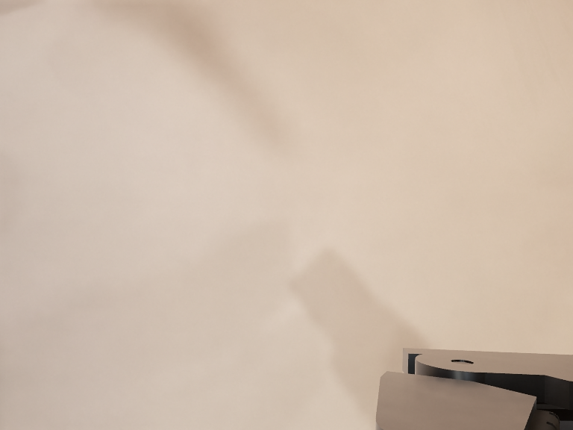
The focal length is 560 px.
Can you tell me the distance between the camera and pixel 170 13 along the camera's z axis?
0.588ft

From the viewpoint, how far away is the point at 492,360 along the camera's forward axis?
0.255 feet

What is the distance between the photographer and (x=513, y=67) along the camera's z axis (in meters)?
0.260

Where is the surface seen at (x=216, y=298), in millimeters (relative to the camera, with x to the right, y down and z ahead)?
(-22, 26, 175)

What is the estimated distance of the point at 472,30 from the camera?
0.249 meters

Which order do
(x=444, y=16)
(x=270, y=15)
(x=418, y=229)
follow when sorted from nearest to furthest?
(x=270, y=15)
(x=418, y=229)
(x=444, y=16)

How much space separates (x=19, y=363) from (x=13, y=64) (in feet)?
0.268

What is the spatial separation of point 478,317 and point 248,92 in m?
0.132

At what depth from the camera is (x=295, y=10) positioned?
20.3 cm

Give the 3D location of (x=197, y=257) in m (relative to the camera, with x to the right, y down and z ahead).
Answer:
(-0.028, 0.013, 0.174)

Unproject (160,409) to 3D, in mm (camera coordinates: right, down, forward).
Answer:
(-37, 57, 163)

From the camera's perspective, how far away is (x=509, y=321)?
23.8cm

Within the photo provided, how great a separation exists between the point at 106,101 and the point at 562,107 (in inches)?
8.65

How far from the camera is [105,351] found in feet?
0.516

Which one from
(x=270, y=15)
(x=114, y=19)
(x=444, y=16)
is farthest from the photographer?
(x=444, y=16)

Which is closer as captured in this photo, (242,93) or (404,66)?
(242,93)

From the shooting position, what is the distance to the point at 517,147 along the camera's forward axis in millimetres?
254

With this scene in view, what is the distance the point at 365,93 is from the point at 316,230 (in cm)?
5.9

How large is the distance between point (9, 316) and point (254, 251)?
74 mm

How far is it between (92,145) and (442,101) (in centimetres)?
14.5

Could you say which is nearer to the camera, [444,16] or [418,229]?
[418,229]

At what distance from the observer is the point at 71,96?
0.528 ft

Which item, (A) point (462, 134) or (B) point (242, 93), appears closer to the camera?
(B) point (242, 93)
